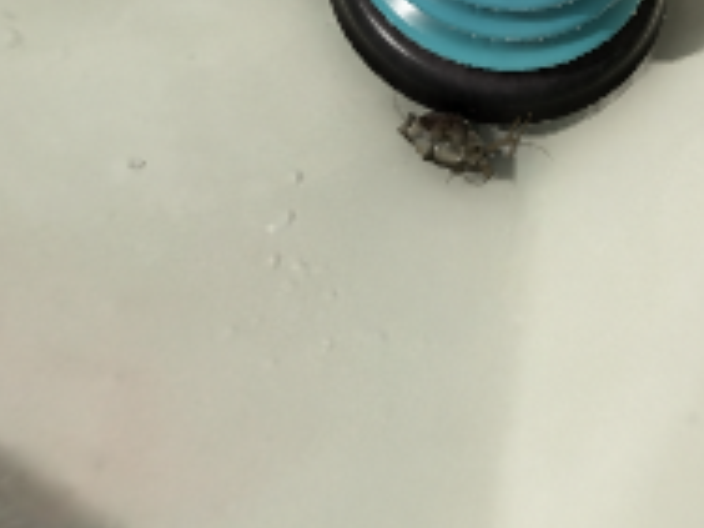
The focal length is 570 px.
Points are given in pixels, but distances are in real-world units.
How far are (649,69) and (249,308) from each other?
11.8cm

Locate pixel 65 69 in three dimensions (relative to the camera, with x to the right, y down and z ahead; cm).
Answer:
(-6.0, -4.8, 16.2)

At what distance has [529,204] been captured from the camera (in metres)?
0.146

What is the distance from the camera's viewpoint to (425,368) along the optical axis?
13.6cm

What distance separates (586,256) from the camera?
0.426 feet

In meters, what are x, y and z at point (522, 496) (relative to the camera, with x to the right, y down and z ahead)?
(0.038, 0.047, 0.121)

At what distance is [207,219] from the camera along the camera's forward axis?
149mm

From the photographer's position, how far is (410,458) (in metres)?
0.131

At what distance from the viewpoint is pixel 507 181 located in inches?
5.89

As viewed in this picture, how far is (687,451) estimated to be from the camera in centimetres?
9.6

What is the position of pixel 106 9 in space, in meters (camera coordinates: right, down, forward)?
(-0.054, -0.065, 0.163)

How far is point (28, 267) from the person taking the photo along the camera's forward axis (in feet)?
0.483

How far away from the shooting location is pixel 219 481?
0.436 feet
